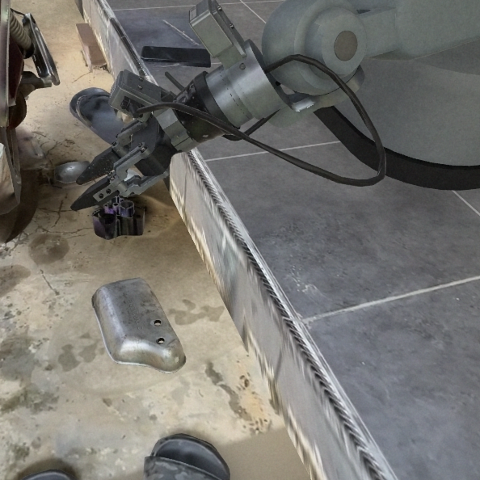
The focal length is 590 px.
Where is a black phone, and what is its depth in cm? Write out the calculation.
Pixel: (170, 52)
Edges: (140, 53), (210, 58)
Span in the image = √((210 − 140)² + (58 − 53)²) = 70 px
Physical span ≈ 16.5 cm
Depth = focal length × physical span / span in the image = 590 × 16.5 / 70 = 139.1 cm
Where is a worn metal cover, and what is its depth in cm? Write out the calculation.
Pixel: (132, 324)
Edges: (105, 345), (165, 315)
Span in the image = √((165 − 105)² + (345 − 315)²) = 67 px
Physical span ≈ 10.6 cm
Depth = focal length × physical span / span in the image = 590 × 10.6 / 67 = 93.3 cm
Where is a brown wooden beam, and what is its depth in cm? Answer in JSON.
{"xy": [85, 39], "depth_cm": 182.7}
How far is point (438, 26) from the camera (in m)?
0.573
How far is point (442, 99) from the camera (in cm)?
86.7
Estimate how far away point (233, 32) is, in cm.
54.5
